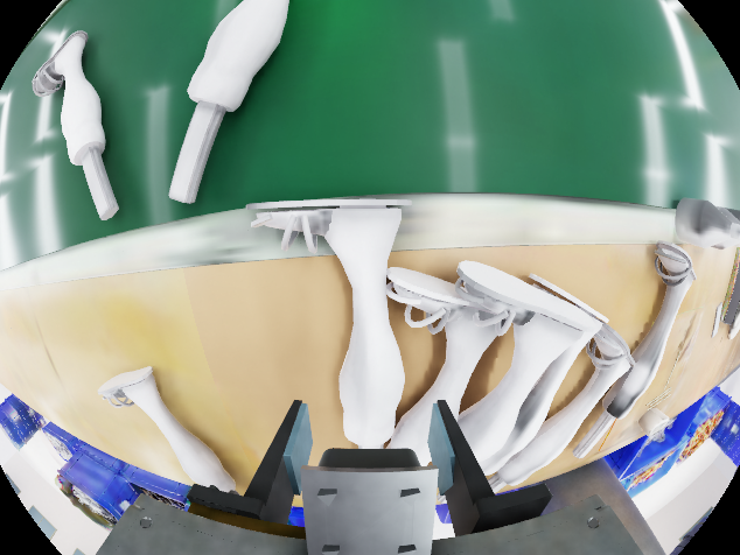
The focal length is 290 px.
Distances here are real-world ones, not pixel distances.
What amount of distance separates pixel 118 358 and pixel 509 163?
394 mm

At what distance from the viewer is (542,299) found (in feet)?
0.450

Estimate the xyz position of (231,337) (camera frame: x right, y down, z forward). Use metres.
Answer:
(-0.105, 0.046, 0.196)

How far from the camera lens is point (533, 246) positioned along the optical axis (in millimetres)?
175

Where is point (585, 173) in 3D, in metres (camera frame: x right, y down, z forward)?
(0.164, -0.079, 0.164)

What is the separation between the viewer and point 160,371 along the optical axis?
210 millimetres

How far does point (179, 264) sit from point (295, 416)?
14.4 cm

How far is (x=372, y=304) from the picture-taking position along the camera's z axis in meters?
0.159

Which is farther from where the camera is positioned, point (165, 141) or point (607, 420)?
point (607, 420)

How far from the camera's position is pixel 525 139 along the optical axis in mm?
160

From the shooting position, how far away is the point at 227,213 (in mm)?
170

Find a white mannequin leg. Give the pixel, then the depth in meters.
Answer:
(678, 259), 0.138 meters

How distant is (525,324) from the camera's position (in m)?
0.137

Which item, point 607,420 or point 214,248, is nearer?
point 214,248

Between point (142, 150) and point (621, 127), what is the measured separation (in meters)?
0.393

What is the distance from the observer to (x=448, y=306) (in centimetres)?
15.0

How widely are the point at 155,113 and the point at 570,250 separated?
1.095 feet

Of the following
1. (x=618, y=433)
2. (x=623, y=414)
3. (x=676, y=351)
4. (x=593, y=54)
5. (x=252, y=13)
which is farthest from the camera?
(x=618, y=433)
